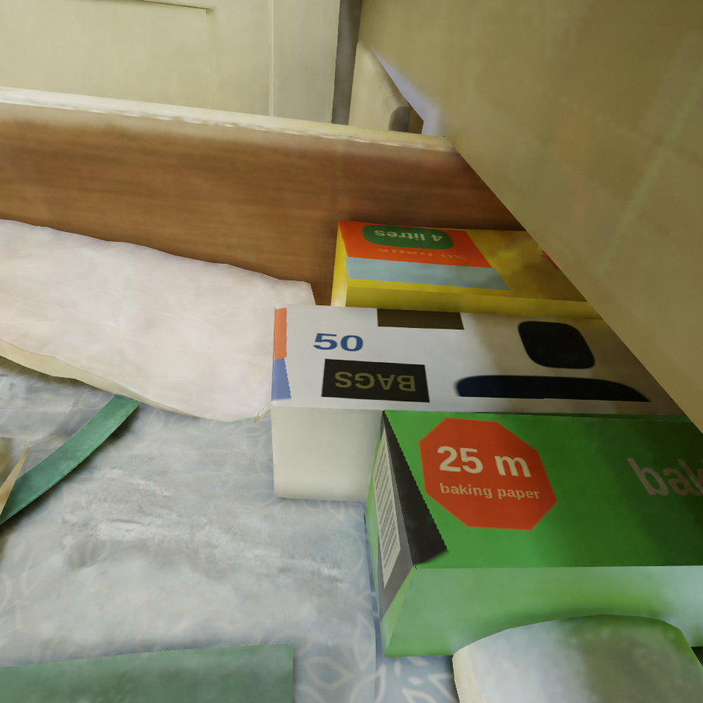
Assess if the cream panel seen at column 394, row 114 is at a larger distance from the camera than point column 496, row 571. Answer: Yes.
depth from camera for point column 246, row 654
(in cm) Roughly is fine. Answer: 11 cm.
what depth is point column 509, row 531 at
(in cm) Roughly is fine. Answer: 10 cm.
So how far away from us is point column 416, row 27 in this picture in cm? Roughly is fine. Answer: 27 cm.
What's the camera depth reading for point column 595, row 673 in cm? Roughly is fine. Answer: 10 cm.
which one is more distant point column 578, row 128 or point column 175, row 59 Answer: Point column 175, row 59.
How far is the cream panel seen at column 394, row 114 to point column 578, row 128 in cm? Roughly is fine. Answer: 16 cm.
